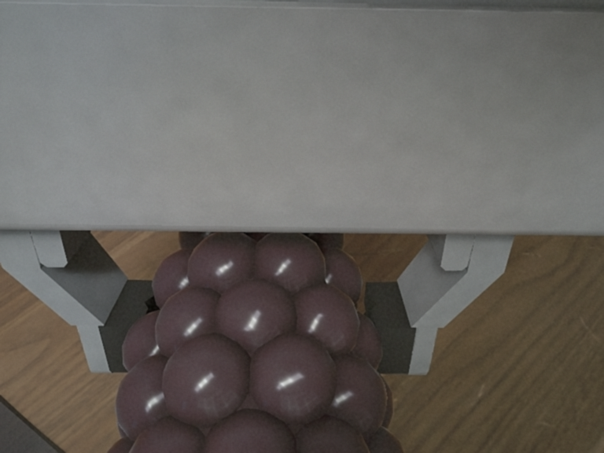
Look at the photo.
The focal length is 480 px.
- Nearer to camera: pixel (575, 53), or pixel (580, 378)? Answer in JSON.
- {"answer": "pixel (575, 53)"}
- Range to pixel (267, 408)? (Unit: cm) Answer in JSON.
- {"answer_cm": 8.4}
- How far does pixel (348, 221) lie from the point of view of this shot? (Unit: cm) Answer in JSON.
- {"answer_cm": 8.6}
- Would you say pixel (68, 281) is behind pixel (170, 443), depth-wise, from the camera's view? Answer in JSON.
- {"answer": true}
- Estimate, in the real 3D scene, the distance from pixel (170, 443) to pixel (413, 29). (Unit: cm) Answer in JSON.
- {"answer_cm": 7.6}
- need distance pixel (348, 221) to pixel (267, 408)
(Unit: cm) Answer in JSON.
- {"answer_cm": 3.6}
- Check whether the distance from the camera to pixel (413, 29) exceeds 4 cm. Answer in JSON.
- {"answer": true}
